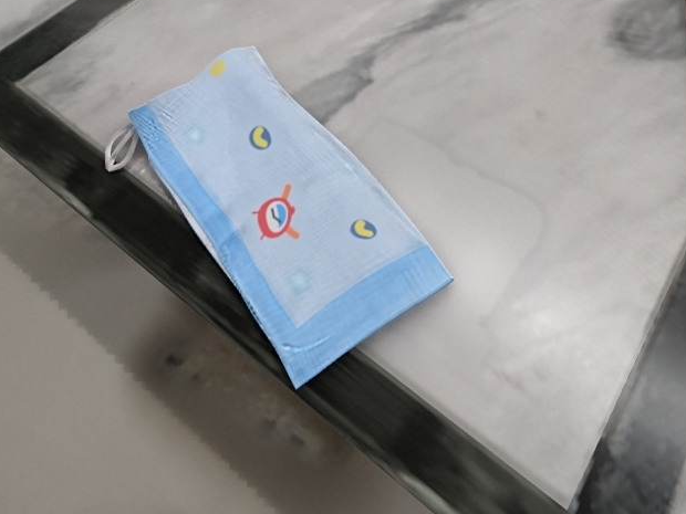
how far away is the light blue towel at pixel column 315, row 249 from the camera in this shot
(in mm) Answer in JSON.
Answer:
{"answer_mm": 226}
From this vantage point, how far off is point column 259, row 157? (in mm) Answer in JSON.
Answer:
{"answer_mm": 256}
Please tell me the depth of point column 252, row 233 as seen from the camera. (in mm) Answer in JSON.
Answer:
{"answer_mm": 234}
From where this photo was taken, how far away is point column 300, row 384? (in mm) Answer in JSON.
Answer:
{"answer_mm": 202}
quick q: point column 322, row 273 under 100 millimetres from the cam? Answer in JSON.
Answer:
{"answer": false}
